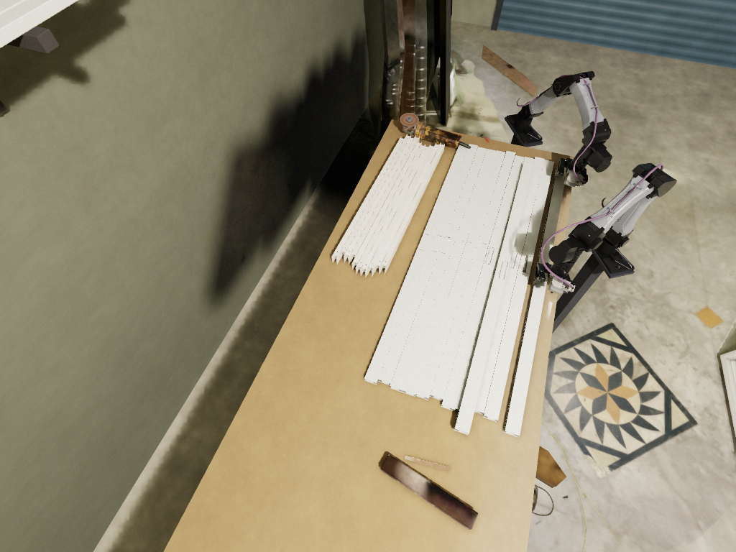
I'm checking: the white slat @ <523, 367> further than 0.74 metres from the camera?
Yes
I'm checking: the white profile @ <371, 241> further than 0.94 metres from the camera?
Yes
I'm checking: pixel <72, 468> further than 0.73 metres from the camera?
Yes
